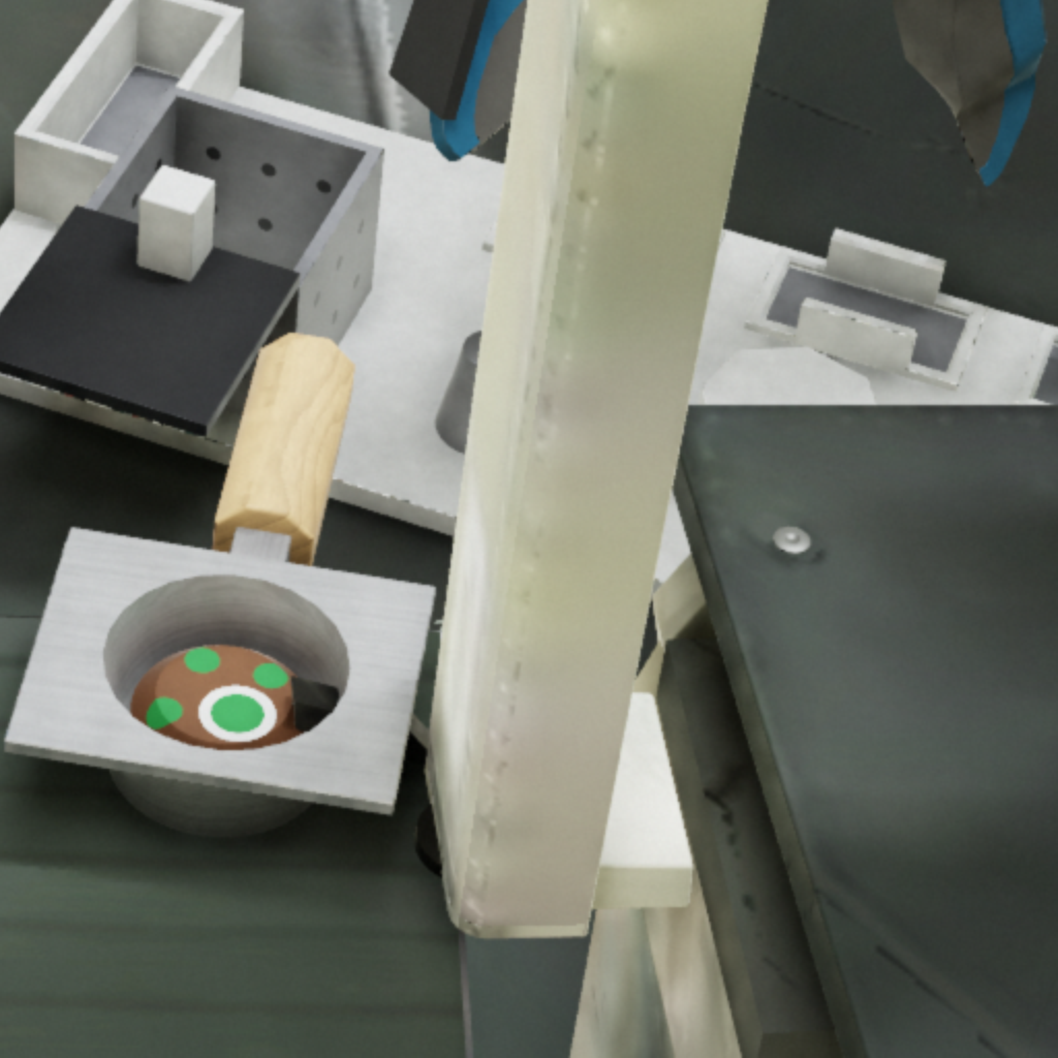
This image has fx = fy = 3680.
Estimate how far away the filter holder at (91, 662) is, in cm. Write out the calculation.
Actual size ≈ 6.5 cm
Edges: (70, 528), (425, 638)
Size in pixels = √((425 − 70)² + (638 − 528)²) = 372 px
Depth = focal length × actual size ÷ size in pixels = 3680 × 6.5 ÷ 372 = 64.3 cm
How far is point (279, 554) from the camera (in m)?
0.646
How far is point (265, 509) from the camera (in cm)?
64.7
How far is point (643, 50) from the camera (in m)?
0.485
